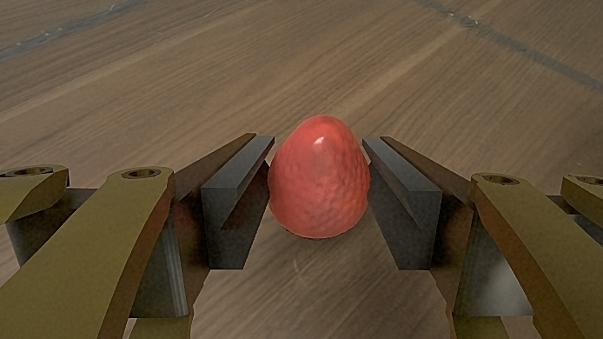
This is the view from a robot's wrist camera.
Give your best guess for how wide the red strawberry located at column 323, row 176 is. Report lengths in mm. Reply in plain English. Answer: Measured across, the red strawberry located at column 323, row 176 comes to 43 mm.
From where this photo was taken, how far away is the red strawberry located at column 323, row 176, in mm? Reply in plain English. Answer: The red strawberry located at column 323, row 176 sits 97 mm from the camera.
